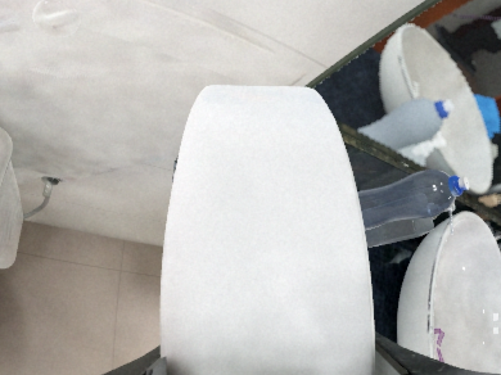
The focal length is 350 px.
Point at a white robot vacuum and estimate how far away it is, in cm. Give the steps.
Location: (305, 352)
Edges: (160, 305), (372, 305)
Size in the image = 372 − 160 = 212 px
Real size ≈ 6.4 cm
Depth = focal length × real size ÷ size in the image = 350 × 6.4 ÷ 212 = 10.6 cm
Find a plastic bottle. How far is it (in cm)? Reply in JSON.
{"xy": [432, 198], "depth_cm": 41.0}
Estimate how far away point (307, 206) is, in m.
0.11
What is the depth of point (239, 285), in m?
0.10
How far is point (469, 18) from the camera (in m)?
0.22
